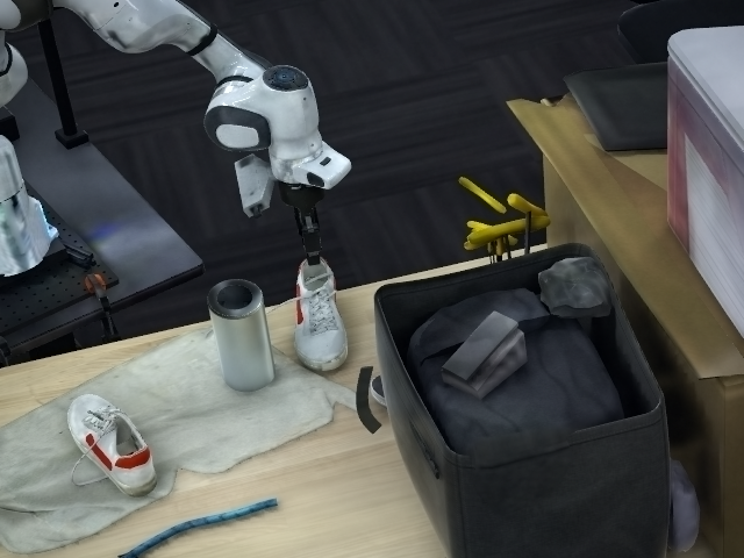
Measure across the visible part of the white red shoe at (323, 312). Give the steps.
Real size ≈ 7.3 cm
Endpoints: (296, 317), (338, 310)
Apparent size = √((338 − 296)² + (317 − 310)²) = 43 px
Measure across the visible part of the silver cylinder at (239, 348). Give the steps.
Real size ≈ 8.5 cm
Endpoints: (217, 352), (270, 343)
Apparent size = √((270 − 217)² + (352 − 343)²) = 54 px
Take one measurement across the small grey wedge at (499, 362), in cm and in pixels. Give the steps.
Real size ≈ 10.7 cm
Endpoints: (455, 387), (525, 349)
Apparent size = √((525 − 455)² + (387 − 349)²) = 80 px
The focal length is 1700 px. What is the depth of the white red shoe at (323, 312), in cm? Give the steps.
Depth = focal length × real size ÷ apparent size = 1700 × 7.3 ÷ 43 = 288.6 cm
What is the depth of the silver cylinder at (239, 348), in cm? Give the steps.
Depth = focal length × real size ÷ apparent size = 1700 × 8.5 ÷ 54 = 267.6 cm
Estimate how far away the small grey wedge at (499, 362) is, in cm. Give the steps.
Depth = focal length × real size ÷ apparent size = 1700 × 10.7 ÷ 80 = 227.4 cm
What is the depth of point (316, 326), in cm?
277.9
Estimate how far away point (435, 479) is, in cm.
225.9
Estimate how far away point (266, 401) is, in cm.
269.8
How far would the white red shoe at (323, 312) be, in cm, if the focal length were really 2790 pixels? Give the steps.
Depth = focal length × real size ÷ apparent size = 2790 × 7.3 ÷ 43 = 473.7 cm
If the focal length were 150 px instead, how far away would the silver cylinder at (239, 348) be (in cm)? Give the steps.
Depth = focal length × real size ÷ apparent size = 150 × 8.5 ÷ 54 = 23.6 cm
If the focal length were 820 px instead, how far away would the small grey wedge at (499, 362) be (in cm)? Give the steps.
Depth = focal length × real size ÷ apparent size = 820 × 10.7 ÷ 80 = 109.7 cm
